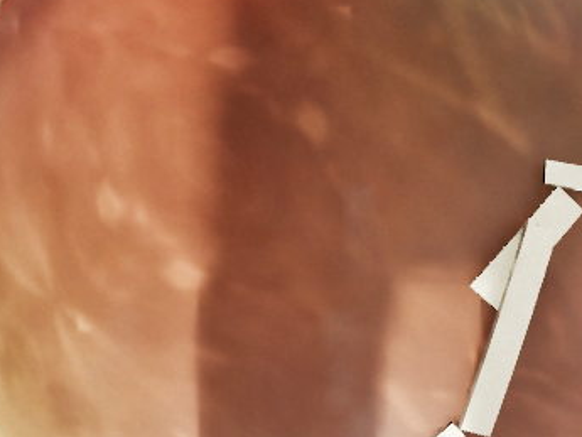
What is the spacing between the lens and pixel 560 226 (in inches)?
3.53

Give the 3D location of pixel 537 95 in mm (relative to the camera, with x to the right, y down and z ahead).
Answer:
(42, -22, 96)

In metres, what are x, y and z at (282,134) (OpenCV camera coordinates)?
(-0.002, -0.014, 0.101)

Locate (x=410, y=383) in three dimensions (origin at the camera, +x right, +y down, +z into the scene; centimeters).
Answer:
(1.9, 2.7, 9.2)

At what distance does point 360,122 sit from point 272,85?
1.7 cm

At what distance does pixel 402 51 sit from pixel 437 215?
0.030m

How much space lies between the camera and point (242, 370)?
0.317ft

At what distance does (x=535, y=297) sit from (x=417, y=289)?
0.063 feet

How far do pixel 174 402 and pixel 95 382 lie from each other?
0.016 metres

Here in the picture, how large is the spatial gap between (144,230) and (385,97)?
0.047 m

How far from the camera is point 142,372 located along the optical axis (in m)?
0.099

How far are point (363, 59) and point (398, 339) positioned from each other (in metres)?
0.048

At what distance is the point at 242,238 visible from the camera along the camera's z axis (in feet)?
0.326

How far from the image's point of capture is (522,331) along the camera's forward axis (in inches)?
3.45

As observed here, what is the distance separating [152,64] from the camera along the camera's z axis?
106 mm

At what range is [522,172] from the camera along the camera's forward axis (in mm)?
94

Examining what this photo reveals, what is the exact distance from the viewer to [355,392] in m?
0.093

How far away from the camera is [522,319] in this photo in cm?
8.8
